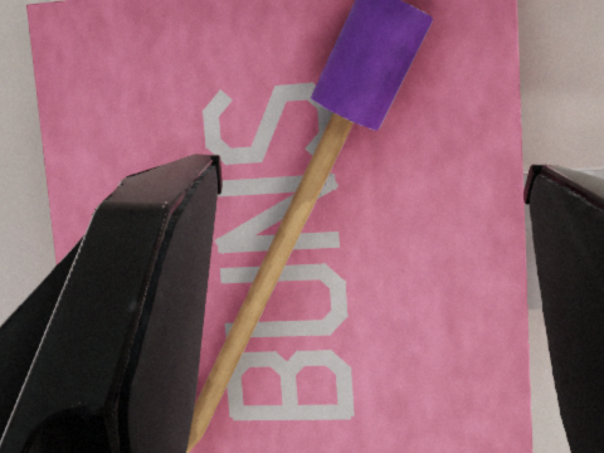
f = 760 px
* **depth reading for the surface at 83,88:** 148 mm.
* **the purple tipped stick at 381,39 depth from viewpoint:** 125 mm.
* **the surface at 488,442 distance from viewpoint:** 146 mm.
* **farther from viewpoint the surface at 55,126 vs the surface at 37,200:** The surface at 37,200.
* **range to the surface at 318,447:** 151 mm.
